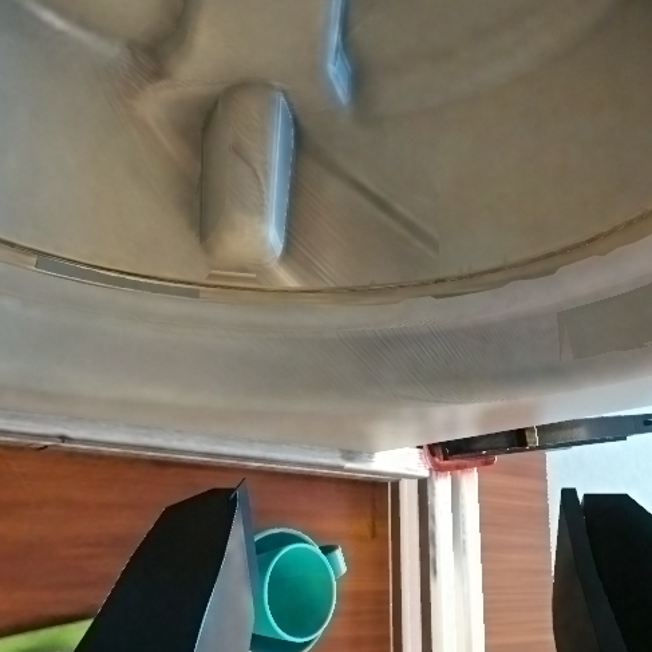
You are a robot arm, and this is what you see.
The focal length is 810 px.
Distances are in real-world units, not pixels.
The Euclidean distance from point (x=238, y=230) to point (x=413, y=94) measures three inches.
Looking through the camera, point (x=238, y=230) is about eleven inches away.
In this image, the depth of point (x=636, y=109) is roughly nine inches.
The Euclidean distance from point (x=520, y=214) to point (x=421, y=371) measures three inches.
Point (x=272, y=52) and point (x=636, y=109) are five inches apart.
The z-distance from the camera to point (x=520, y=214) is eleven inches.
